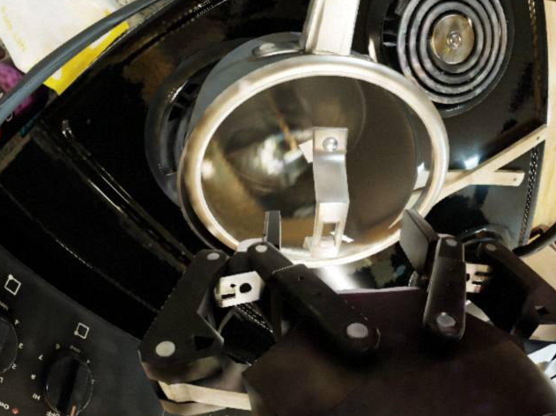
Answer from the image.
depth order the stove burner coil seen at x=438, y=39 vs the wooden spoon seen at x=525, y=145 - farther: The wooden spoon.
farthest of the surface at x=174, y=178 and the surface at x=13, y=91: The surface at x=174, y=178.
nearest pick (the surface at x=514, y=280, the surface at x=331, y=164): The surface at x=514, y=280.
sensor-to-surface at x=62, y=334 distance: 0.203 meters.
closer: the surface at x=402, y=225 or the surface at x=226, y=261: The surface at x=226, y=261.
